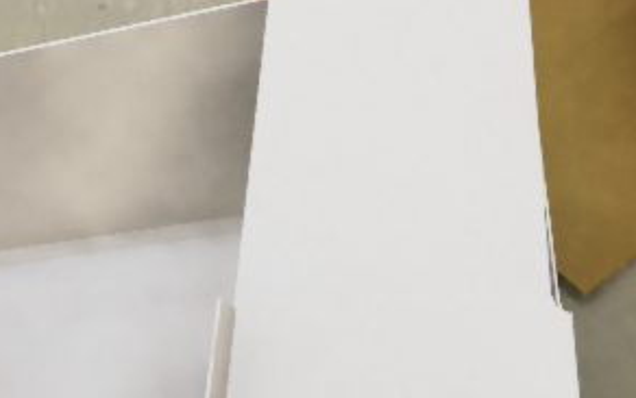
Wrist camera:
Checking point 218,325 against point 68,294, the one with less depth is point 218,325.
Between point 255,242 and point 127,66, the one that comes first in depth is point 255,242.
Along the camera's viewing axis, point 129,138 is 0.223 m out.
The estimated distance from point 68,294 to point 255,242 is 0.101 m.
